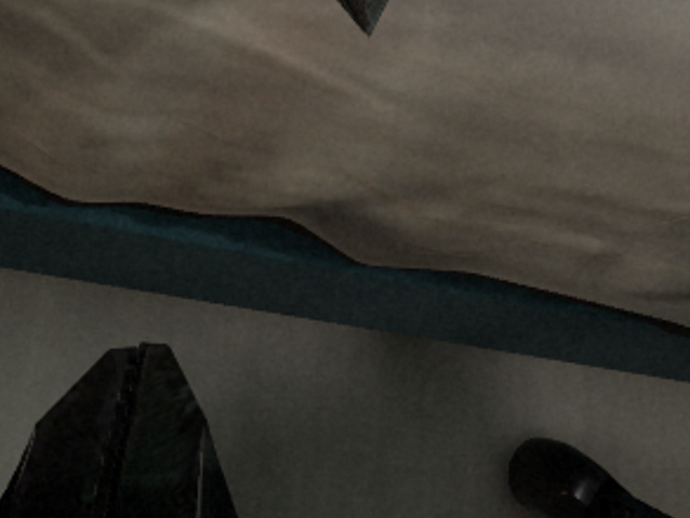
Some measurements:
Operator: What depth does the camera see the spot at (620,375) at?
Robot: ~84.1 cm.
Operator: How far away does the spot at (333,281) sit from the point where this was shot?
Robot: ~57.1 cm.
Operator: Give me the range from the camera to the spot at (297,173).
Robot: ~38.3 cm.
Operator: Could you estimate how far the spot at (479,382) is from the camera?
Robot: ~78.3 cm.
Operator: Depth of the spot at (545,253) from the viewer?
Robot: ~45.7 cm.
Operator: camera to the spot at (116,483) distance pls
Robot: ~9.1 cm.
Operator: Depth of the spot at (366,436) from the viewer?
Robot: ~73.4 cm.
